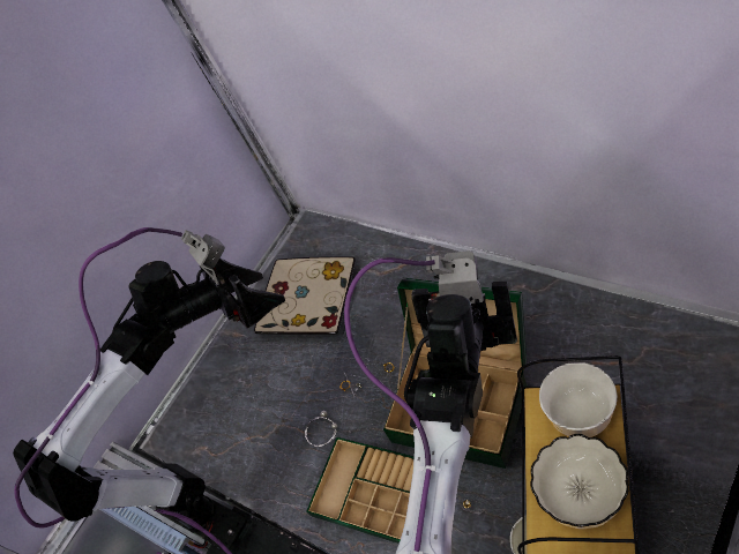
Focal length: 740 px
The nearer to the camera, of the white scalloped dish near (586, 488) and the surface at (348, 525), is the white scalloped dish near (586, 488).
The surface at (74, 537) appears at a camera distance of 1.52 metres.
distance from the white scalloped dish near (586, 488) to the surface at (348, 525) is roughly 0.46 metres
Measured from the camera, the surface at (122, 457) is 1.61 metres away.
The Euclidean distance from the surface at (277, 169) to the surface at (681, 525) measures 1.16 metres.
Depth comparison of the surface at (348, 543) and the surface at (277, 169): the farther is the surface at (277, 169).
